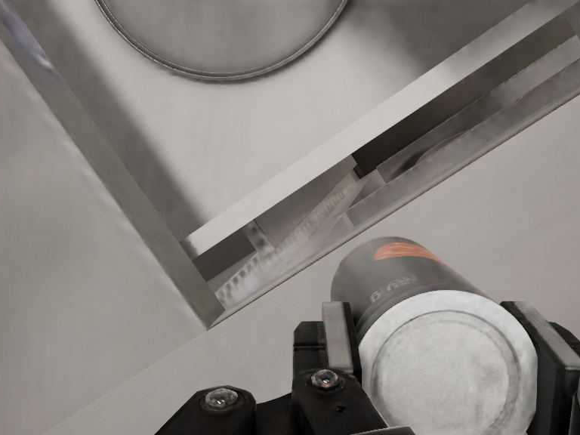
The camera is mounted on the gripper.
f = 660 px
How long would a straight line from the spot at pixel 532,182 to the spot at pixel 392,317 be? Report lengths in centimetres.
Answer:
23.9cm
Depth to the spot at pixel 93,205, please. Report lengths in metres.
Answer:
0.411m
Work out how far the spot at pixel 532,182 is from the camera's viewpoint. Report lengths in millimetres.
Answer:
346mm
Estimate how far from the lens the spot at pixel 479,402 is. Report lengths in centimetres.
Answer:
13.8cm
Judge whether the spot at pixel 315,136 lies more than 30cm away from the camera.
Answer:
yes
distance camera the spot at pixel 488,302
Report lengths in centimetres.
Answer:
13.5cm
